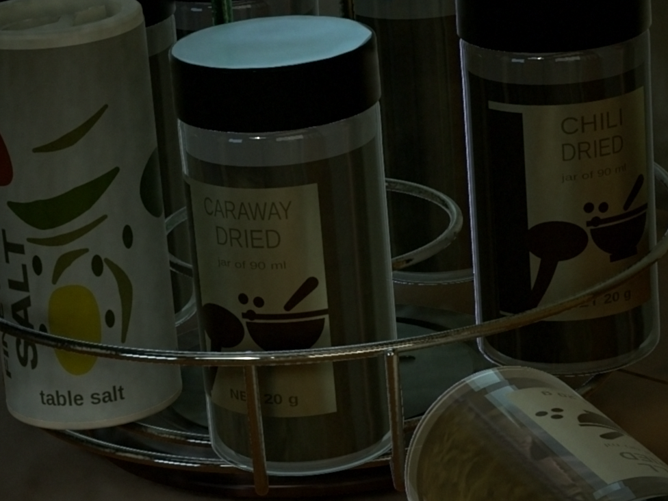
sensor-to-spot at <286, 210> distance - 56.0 cm
distance from camera to the spot at <246, 296> - 56.8 cm
camera-to-spot at <640, 429> distance - 63.6 cm
point-to-point distance the spot at <286, 210>–the spot at <246, 296> - 2.1 cm
